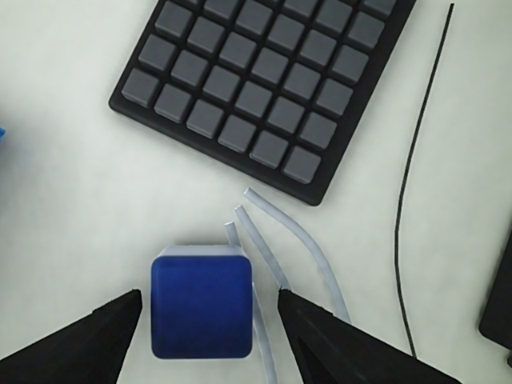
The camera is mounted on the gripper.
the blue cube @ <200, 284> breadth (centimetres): 4.5
